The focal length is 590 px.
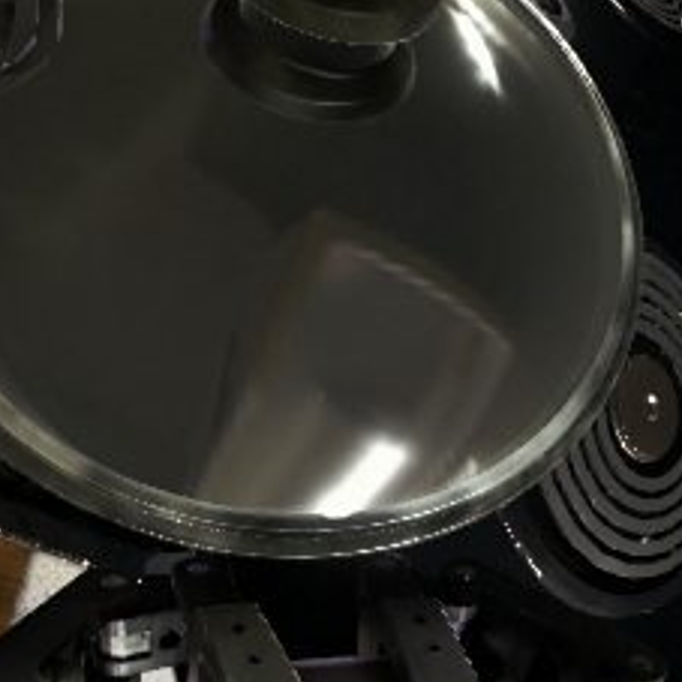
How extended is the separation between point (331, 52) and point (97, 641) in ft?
0.410

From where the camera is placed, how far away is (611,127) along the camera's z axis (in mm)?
157

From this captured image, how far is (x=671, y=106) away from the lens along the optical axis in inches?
16.64

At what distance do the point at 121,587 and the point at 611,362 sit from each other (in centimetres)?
12.2

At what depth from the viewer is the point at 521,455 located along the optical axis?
118 millimetres

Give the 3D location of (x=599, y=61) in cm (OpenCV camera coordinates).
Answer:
(21.3, -21.8, 40.2)

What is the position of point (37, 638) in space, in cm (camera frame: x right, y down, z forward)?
(-4.9, 5.0, 7.9)

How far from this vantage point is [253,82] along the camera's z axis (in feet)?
0.324

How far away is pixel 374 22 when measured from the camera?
0.274 ft

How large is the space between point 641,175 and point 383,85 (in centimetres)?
35.3

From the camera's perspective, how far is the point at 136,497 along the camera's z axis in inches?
3.69

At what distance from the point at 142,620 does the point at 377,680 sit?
48mm

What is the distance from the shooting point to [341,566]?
11.3cm

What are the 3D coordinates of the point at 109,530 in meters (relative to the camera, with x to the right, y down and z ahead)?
(-0.092, 0.077, 0.214)

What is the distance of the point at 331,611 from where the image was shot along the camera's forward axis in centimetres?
10.7

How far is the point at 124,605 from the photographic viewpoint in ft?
0.321
